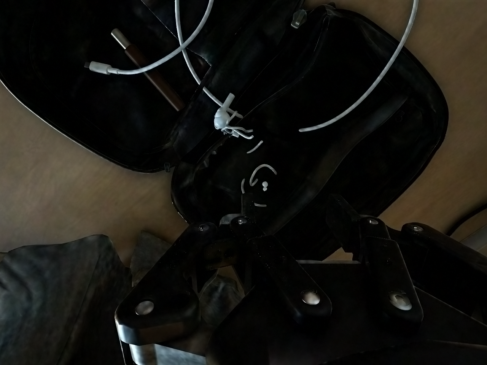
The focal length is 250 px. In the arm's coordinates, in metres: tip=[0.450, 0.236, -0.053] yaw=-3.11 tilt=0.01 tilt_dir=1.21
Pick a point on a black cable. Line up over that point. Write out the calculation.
Black cable: pixel (470, 215)
Going straight down, the gripper lands at: (279, 181)
Offset right in the picture ≈ 0.207 m
Offset up in the picture ≈ -0.048 m
Picture right, in the arm's axes = (cos(yaw), sin(yaw)) = (cos(-3.11), sin(-3.11)) = (-1.000, -0.032)
Picture up, in the arm's axes = (-sin(yaw), cos(yaw)) = (0.032, -1.000)
Move = offset right × picture right + offset up × picture up = 0.207 × (-1.000, -0.032) + (-0.048) × (0.032, -1.000) = (-0.209, 0.041) m
Goal = tip + move = (0.450, 0.236) + (-0.209, 0.041) = (0.241, 0.277) m
Distance to move = √((-0.209)² + 0.041²) = 0.213 m
Already lined up (within 0.02 m)? 0.213 ≥ 0.02, so no
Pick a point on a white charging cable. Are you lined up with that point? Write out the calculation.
White charging cable: pixel (100, 68)
Going straight down, the gripper lands at: (279, 181)
Offset right in the picture ≈ -0.146 m
Offset up in the picture ≈ 0.090 m
Picture right, in the arm's axes = (cos(yaw), sin(yaw)) = (cos(-3.11), sin(-3.11)) = (-1.000, -0.032)
Picture up, in the arm's axes = (-sin(yaw), cos(yaw)) = (0.032, -1.000)
Move = offset right × picture right + offset up × picture up = -0.146 × (-1.000, -0.032) + 0.090 × (0.032, -1.000) = (0.149, -0.085) m
Goal = tip + move = (0.450, 0.236) + (0.149, -0.085) = (0.599, 0.151) m
Distance to move = √(0.149² + (-0.085)²) = 0.172 m
Lined up (within 0.02 m)? 0.172 ≥ 0.02, so no
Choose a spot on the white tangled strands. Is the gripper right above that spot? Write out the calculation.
White tangled strands: pixel (221, 117)
Going straight down, the gripper lands at: (279, 181)
Offset right in the picture ≈ -0.049 m
Offset up in the picture ≈ 0.053 m
Picture right, in the arm's axes = (cos(yaw), sin(yaw)) = (cos(-3.11), sin(-3.11)) = (-1.000, -0.032)
Picture up, in the arm's axes = (-sin(yaw), cos(yaw)) = (0.032, -1.000)
Move = offset right × picture right + offset up × picture up = -0.049 × (-1.000, -0.032) + 0.053 × (0.032, -1.000) = (0.051, -0.051) m
Goal = tip + move = (0.450, 0.236) + (0.051, -0.051) = (0.501, 0.185) m
Distance to move = √(0.051² + (-0.051)²) = 0.072 m
Lined up (within 0.02 m)? 0.072 ≥ 0.02, so no
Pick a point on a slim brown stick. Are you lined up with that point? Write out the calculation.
Slim brown stick: pixel (160, 81)
Going straight down, the gripper lands at: (279, 181)
Offset right in the picture ≈ -0.099 m
Offset up in the picture ≈ 0.080 m
Picture right, in the arm's axes = (cos(yaw), sin(yaw)) = (cos(-3.11), sin(-3.11)) = (-1.000, -0.032)
Picture up, in the arm's axes = (-sin(yaw), cos(yaw)) = (0.032, -1.000)
Move = offset right × picture right + offset up × picture up = -0.099 × (-1.000, -0.032) + 0.080 × (0.032, -1.000) = (0.102, -0.077) m
Goal = tip + move = (0.450, 0.236) + (0.102, -0.077) = (0.552, 0.159) m
Distance to move = √(0.102² + (-0.077)²) = 0.128 m
Lined up (within 0.02 m)? 0.128 ≥ 0.02, so no
